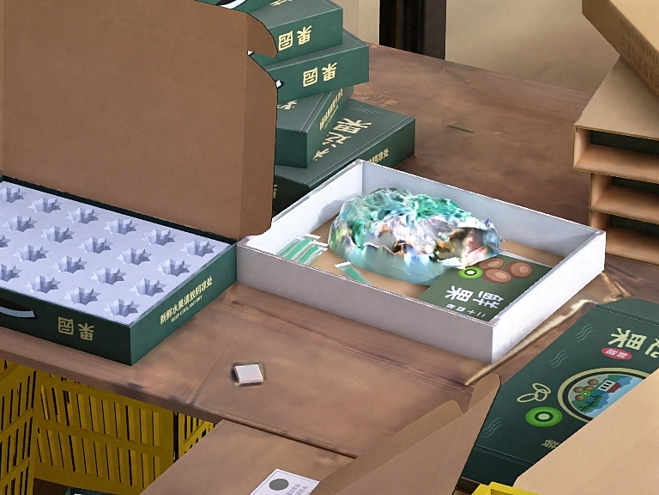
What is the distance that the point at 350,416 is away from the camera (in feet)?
13.135

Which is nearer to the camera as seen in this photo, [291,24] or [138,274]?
[138,274]

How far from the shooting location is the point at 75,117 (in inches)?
173.22

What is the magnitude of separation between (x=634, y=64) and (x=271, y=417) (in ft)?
2.955

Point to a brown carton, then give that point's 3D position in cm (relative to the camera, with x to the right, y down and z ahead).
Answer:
(623, 105), at (45.2, -21.9, 436.8)

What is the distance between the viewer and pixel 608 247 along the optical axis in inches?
174.57

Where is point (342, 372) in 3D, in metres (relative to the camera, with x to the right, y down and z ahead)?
(0.019, 0.181, 4.109)

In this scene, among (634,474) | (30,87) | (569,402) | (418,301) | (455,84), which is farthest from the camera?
(455,84)

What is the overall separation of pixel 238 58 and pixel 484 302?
20.28 inches

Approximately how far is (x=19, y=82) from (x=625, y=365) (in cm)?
109.0

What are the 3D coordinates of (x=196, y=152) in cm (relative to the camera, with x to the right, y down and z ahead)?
(-20.1, -14.4, 430.6)

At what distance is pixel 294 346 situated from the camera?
4.173m

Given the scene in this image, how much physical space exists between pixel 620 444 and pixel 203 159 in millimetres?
970

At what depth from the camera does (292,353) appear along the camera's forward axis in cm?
415.5

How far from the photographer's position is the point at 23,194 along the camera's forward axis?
4466mm

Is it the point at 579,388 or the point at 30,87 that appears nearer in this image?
the point at 579,388

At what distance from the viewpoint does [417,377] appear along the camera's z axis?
409.7cm

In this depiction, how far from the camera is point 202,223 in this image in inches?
171.09
